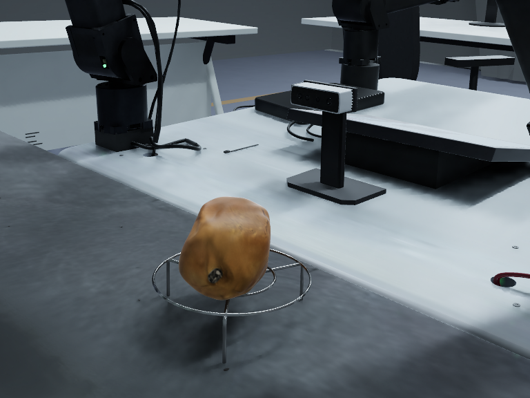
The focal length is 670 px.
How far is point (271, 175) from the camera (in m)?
0.769
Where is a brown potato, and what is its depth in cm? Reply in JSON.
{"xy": [210, 251], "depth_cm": 41.2}
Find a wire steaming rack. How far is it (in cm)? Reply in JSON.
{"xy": [224, 340], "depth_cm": 41.1}
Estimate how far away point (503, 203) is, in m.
0.682
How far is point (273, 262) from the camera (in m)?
0.560
